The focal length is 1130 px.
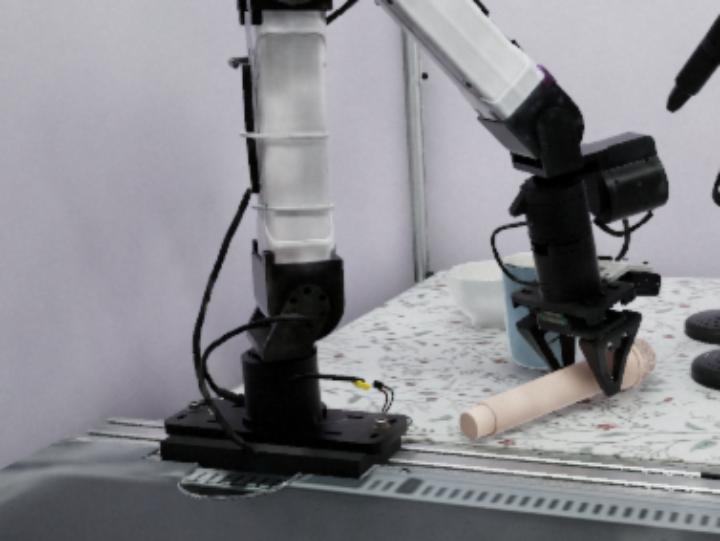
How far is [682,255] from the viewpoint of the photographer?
62.14 inches

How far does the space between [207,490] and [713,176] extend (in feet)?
3.040

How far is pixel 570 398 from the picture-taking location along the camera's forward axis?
1014 mm

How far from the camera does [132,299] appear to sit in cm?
113.0

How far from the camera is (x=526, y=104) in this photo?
0.936 metres

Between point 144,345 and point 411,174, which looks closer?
point 144,345

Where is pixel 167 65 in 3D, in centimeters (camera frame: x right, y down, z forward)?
(-18.9, -20.2, 117.2)

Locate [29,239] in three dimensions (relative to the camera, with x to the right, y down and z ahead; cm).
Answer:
(-27.7, -2.5, 100.6)

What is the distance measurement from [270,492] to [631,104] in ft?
2.987

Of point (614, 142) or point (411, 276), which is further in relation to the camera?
point (411, 276)

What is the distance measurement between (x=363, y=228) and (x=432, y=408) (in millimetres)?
551

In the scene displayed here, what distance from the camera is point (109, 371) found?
3.613ft

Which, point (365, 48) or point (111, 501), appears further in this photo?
point (365, 48)

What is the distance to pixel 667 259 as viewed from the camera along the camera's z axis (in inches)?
62.55

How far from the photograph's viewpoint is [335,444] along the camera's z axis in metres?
0.912

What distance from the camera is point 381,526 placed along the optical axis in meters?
0.800

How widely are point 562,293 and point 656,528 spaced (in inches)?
11.26
